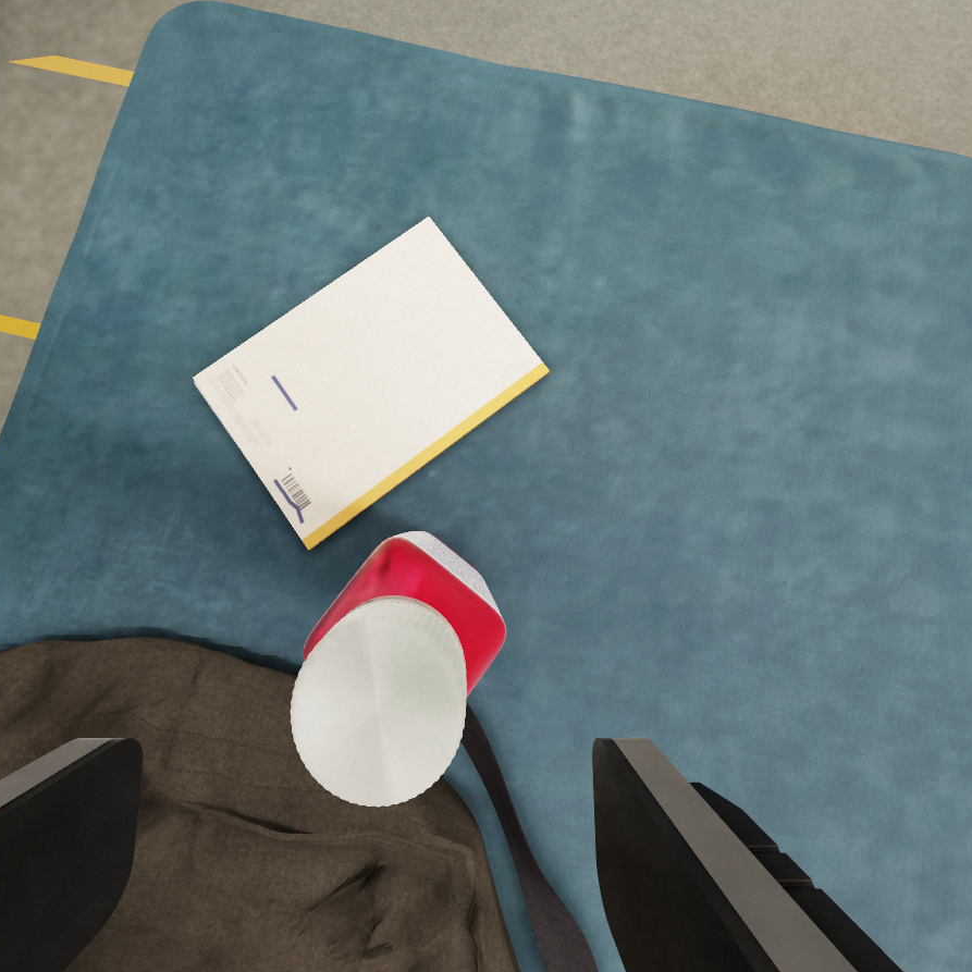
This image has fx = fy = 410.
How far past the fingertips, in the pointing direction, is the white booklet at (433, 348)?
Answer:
About 0.217 m, forward only.
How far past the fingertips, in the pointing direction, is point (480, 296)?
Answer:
About 0.217 m, forward only.
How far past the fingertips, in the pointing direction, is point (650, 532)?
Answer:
About 0.222 m, forward only.
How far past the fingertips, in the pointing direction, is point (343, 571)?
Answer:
About 0.221 m, forward only.
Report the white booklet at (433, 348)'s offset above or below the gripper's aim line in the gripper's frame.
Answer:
Move 0.162 m up.
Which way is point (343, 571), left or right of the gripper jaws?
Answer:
For point (343, 571), it's left.
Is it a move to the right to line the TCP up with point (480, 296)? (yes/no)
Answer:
yes
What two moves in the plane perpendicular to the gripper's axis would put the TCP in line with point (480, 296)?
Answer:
Shift 0.028 m right and 0.201 m up.
